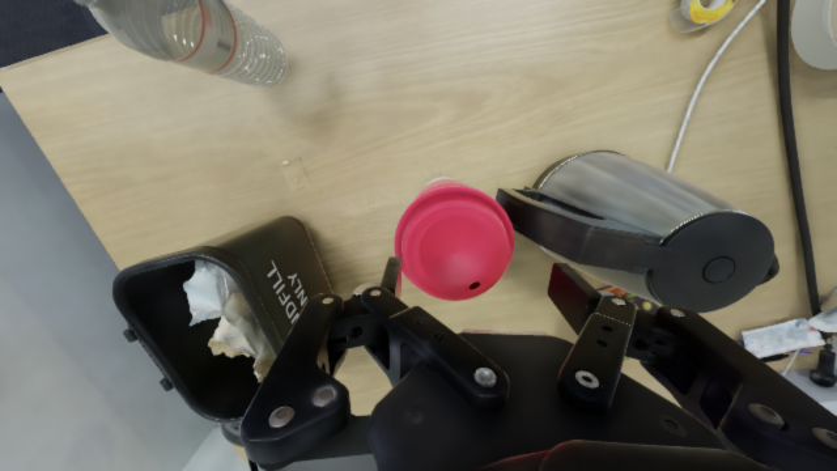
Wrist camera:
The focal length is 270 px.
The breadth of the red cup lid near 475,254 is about 9 centimeters.
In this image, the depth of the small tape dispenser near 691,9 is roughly 27 centimeters.
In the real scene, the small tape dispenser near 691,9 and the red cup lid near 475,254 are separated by 34 centimeters, point to point.
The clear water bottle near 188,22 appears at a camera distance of 19 centimeters.
